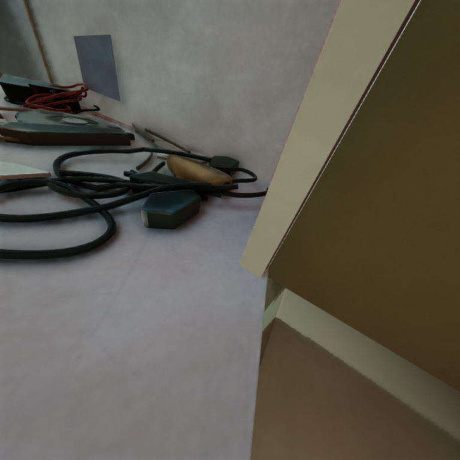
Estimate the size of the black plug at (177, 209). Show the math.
Actual size ≈ 4.0 cm
Endpoints: (141, 213), (199, 207)
Size in the image = √((199 - 141)² + (213 - 207)²) = 58 px
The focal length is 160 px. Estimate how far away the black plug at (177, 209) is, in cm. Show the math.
Distance from the camera = focal length × actual size / size in the image = 160 × 4.0 / 58 = 11.0 cm
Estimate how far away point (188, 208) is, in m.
0.109
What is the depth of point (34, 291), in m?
0.063
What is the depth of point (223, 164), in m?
0.192
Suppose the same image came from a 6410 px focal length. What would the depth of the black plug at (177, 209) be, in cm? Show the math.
Distance from the camera = focal length × actual size / size in the image = 6410 × 4.0 / 58 = 442.1 cm
